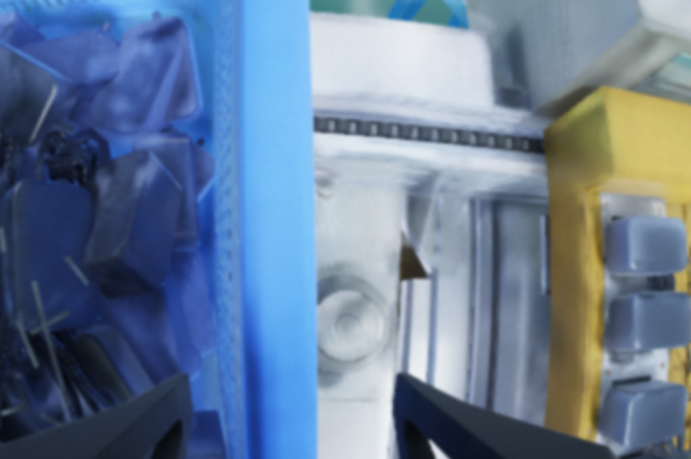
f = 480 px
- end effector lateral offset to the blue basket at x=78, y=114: Left by 10.9 cm.
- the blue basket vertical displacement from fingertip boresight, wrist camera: Up by 7.3 cm.
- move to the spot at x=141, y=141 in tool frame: Left by 7.1 cm, up by 6.0 cm, forward by 10.7 cm.
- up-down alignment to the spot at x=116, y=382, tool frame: Down by 2.1 cm.
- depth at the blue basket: 23.1 cm.
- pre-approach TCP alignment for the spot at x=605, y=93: Right by 20.9 cm, up by 9.0 cm.
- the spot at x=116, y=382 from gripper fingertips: 7.5 cm.
